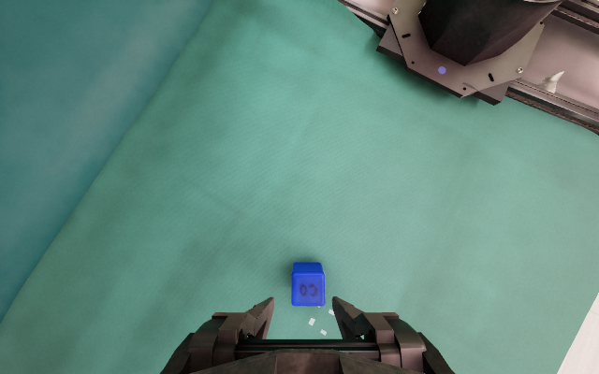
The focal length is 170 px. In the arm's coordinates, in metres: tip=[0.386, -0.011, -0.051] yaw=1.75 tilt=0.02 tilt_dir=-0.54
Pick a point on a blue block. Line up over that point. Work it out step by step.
Blue block: at (305, 294)
Going straight down, the gripper lands at: (303, 293)
Gap right in the image ~ 0.003 m
Gap up in the image ~ -0.001 m
Image right, in the arm's axes = (cos(yaw), sin(yaw)) = (cos(1.75), sin(1.75)) = (-0.178, 0.984)
Image up, in the arm's axes = (-sin(yaw), cos(yaw)) = (-0.984, -0.178)
Move = gap right * image right + gap up * image up = 0.003 * (-0.178, 0.984) + (-0.001) * (-0.984, -0.178) = (0.000, 0.003) m
Goal = tip + move = (0.386, -0.011) + (0.000, 0.003) = (0.386, -0.008) m
Length of the move = sqrt(0.000**2 + 0.003**2) = 0.003 m
Lined up to begin with (within 0.02 m)? 0.003 < 0.02, so yes
